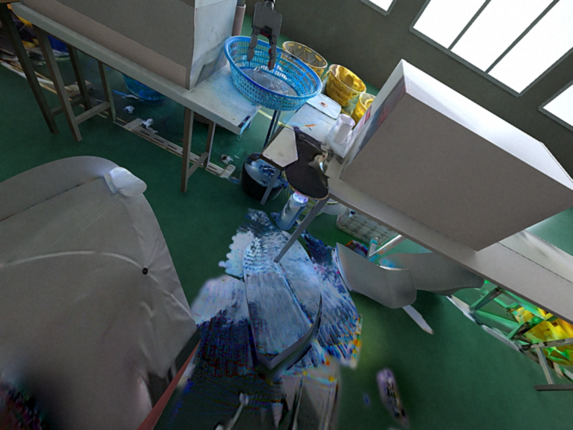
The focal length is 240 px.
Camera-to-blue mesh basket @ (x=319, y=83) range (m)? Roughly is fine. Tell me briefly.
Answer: Roughly 1.3 m.
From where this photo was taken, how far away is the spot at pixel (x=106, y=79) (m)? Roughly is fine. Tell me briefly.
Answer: The depth is 1.5 m.
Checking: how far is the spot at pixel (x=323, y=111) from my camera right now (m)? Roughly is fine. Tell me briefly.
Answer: It's about 1.9 m away.
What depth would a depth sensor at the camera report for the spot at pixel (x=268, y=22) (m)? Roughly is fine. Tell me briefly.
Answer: It's roughly 1.3 m from the lens.
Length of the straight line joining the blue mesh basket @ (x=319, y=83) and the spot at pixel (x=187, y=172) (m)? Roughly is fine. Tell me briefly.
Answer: Approximately 0.9 m.
